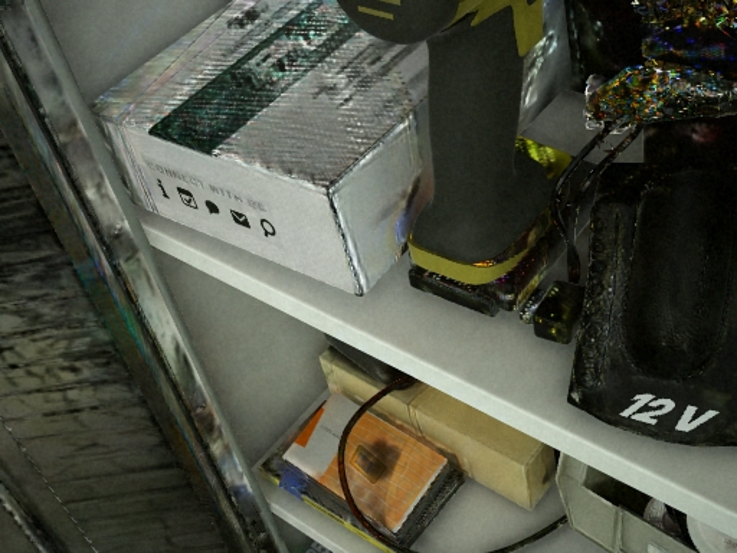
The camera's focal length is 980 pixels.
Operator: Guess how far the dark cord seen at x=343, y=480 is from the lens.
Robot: 75.7 centimeters
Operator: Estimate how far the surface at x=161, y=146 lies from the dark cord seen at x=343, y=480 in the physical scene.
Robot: 32.1 centimeters
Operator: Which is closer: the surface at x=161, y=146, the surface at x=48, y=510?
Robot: the surface at x=161, y=146
